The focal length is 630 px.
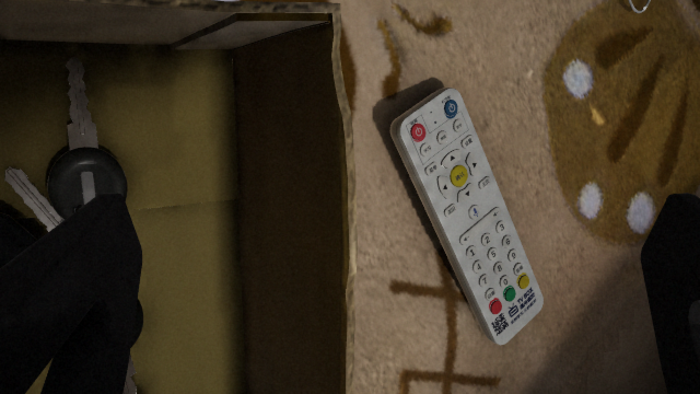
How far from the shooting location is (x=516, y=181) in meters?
0.374

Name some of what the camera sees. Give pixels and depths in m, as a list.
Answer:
- white tv remote (482, 224): 0.341 m

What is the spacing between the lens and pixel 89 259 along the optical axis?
0.256ft

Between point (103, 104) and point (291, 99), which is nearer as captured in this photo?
point (291, 99)

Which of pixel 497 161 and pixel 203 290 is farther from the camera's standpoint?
pixel 497 161

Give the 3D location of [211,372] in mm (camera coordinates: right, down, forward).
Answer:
(-64, 82, 295)

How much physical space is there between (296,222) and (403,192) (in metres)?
0.132

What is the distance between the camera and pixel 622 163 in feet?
1.382

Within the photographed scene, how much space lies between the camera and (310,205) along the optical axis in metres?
0.214

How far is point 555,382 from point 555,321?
42 millimetres

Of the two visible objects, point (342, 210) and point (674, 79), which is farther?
point (674, 79)

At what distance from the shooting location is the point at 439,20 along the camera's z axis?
0.338m

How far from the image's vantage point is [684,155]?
0.443 meters

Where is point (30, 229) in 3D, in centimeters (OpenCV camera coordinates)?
(-12.9, 1.3, 25.5)

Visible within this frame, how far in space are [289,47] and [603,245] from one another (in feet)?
0.965

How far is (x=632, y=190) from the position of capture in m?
0.429

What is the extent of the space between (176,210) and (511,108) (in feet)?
0.658

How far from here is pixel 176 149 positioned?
27.2 centimetres
